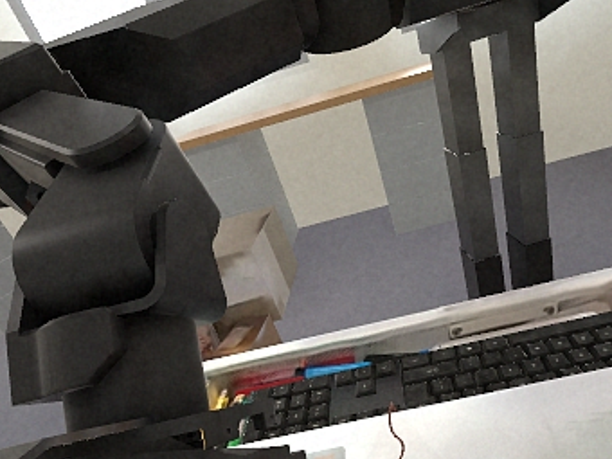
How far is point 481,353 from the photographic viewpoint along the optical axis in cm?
34.8

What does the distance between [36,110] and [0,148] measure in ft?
0.11

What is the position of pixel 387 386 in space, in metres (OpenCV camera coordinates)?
(0.075, 0.140, 0.356)

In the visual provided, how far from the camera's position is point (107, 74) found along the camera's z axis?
46.9cm

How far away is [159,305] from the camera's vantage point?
7.39 inches

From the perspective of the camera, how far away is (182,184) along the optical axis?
25.1cm

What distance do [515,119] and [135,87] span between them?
1.679ft

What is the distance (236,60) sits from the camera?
0.47 metres

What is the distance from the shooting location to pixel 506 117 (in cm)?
68.2

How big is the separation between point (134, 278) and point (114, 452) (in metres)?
0.07

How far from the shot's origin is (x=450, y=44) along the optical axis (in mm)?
625

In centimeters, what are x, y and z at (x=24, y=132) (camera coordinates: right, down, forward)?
(-15.0, -4.8, 28.6)

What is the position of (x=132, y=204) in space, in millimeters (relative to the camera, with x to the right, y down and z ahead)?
(-69, -7, 203)

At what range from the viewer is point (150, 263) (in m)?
0.20

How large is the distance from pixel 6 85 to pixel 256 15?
0.732ft

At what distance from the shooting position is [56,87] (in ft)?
1.19
